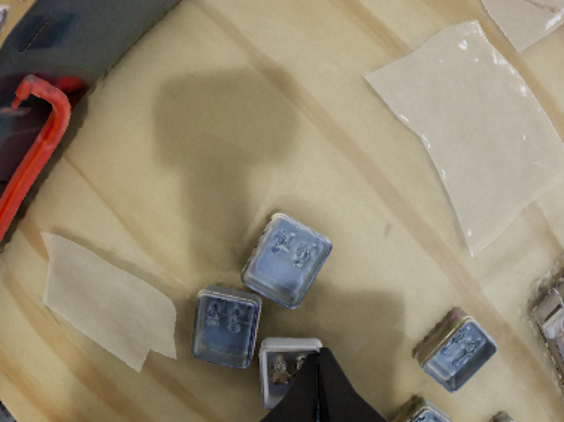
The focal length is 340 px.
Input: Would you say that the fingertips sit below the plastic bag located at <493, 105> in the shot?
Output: Yes.
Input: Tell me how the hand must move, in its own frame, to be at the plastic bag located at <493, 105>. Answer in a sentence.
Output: The move is 6.0 cm to the right, 8.7 cm up and 2.6 cm forward.
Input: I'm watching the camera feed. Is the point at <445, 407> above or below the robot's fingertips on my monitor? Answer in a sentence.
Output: In the image, the point at <445, 407> is below the robot's fingertips.
